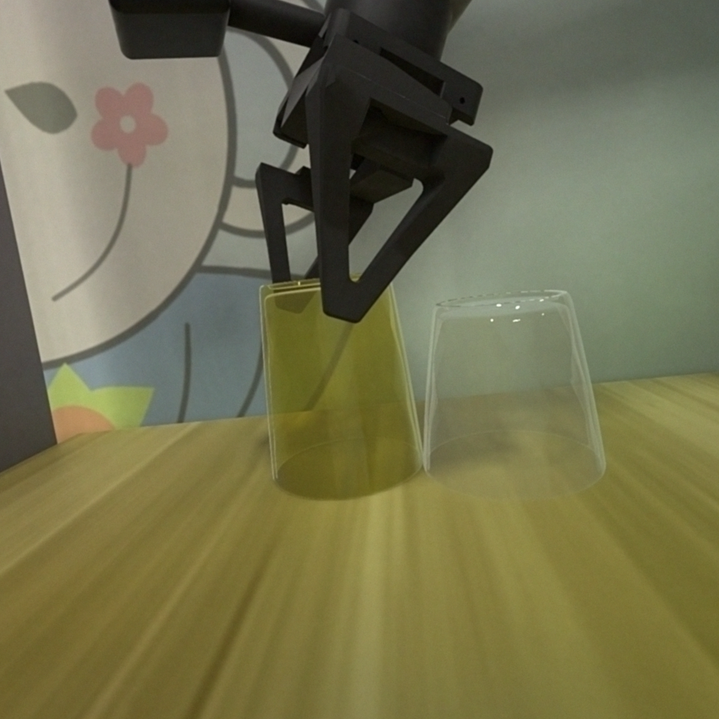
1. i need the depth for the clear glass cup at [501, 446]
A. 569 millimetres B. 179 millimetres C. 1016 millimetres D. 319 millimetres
B
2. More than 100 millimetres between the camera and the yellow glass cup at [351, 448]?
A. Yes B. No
A
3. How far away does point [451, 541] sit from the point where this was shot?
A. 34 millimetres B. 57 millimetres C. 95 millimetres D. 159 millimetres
D
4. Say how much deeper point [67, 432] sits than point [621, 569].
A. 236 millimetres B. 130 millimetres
A
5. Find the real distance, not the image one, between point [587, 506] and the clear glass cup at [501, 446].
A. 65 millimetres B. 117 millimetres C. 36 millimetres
C
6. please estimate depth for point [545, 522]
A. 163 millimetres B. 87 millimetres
A
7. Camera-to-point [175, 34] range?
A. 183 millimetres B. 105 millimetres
A
